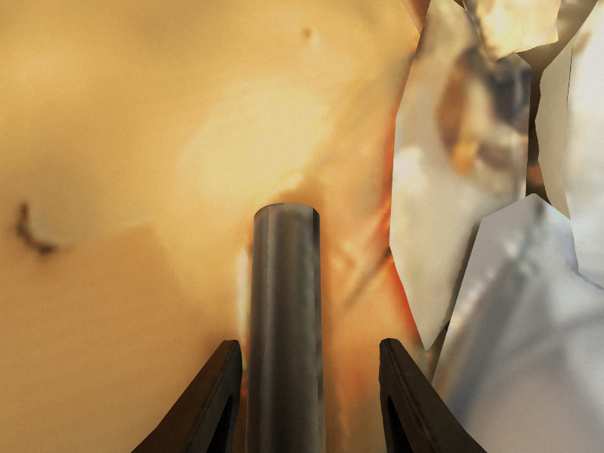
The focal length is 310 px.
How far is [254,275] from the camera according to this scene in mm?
110

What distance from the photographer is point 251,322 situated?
0.356ft

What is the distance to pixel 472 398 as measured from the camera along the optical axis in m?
0.11

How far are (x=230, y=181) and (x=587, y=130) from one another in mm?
145

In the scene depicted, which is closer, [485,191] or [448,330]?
[448,330]

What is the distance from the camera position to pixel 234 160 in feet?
0.46

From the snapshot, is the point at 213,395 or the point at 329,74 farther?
the point at 329,74

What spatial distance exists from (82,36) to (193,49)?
0.05 m

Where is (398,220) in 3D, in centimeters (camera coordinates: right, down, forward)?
(3.7, -0.2, 11.9)

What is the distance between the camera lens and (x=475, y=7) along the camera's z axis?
0.16 meters

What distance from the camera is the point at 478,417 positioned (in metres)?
0.11

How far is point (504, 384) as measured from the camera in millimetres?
115

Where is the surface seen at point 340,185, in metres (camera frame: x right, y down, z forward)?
(0.018, -0.019, 0.144)

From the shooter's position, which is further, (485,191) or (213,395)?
(485,191)

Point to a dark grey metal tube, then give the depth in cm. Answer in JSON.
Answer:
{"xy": [283, 363], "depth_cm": 9.8}

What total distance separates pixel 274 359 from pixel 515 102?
17.7 centimetres

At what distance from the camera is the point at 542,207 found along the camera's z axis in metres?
0.14

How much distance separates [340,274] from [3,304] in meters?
0.13
